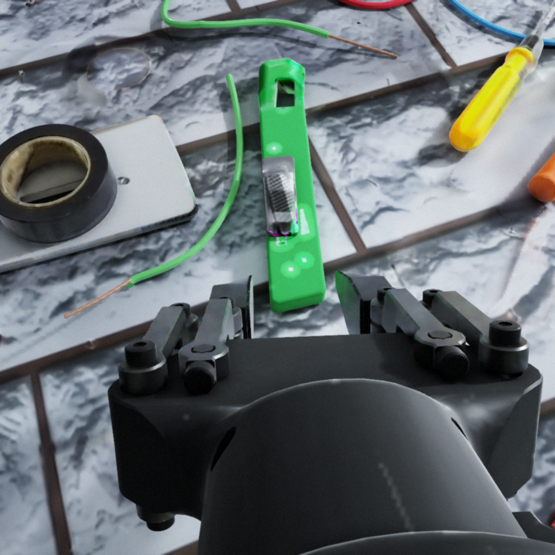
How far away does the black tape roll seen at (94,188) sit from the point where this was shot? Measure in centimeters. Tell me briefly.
The black tape roll seen at (94,188) sits about 25.8 cm away.
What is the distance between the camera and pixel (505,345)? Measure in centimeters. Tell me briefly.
Estimated at 12.0 cm.
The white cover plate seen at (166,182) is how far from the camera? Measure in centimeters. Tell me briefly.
28.1 cm from the camera.
